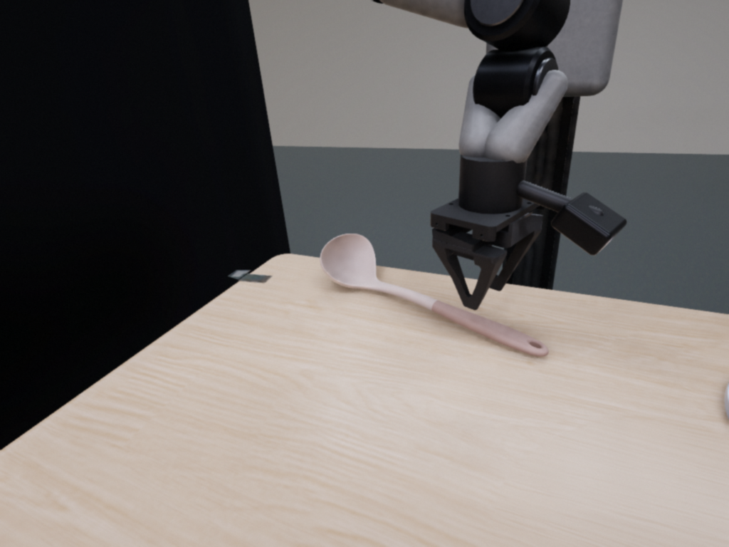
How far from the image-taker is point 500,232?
1.222 feet

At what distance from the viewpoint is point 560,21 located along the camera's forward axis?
0.334m

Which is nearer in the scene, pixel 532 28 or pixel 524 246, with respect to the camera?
pixel 532 28

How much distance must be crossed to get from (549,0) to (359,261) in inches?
14.59

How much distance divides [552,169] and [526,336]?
18.22 inches

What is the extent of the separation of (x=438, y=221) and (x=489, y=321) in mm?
137

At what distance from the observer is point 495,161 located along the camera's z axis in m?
0.355

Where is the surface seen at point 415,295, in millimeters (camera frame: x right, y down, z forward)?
(60, 26, 508)

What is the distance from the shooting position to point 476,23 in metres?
0.333

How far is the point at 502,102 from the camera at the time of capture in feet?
1.171

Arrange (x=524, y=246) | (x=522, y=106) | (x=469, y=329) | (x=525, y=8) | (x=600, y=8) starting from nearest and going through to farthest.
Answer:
(x=525, y=8) → (x=522, y=106) → (x=524, y=246) → (x=469, y=329) → (x=600, y=8)

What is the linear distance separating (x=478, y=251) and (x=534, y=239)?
0.266 feet

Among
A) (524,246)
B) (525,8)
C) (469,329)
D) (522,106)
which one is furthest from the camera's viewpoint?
(469,329)

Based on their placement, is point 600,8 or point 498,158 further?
point 600,8

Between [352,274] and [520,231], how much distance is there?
0.858 feet

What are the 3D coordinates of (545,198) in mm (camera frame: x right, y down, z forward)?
(148, -61, 353)

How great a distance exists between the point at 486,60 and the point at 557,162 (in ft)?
1.513

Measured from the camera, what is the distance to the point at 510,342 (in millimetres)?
430

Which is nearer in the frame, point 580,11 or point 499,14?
point 499,14

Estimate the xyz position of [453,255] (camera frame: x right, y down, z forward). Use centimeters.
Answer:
(8.5, -1.7, 41.2)

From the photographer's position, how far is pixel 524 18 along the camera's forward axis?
0.310 meters

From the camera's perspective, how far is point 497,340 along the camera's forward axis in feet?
1.439

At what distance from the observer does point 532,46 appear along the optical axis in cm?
34.4
